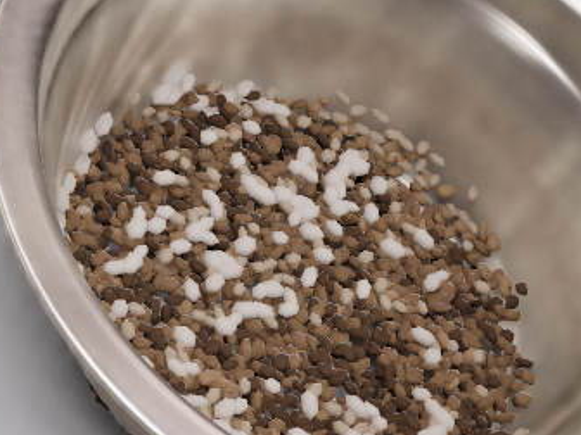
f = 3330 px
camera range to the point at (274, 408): 53.7 centimetres.
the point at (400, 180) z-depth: 57.6 centimetres.
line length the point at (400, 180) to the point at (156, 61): 5.1 centimetres.
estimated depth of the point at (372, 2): 56.2 centimetres.
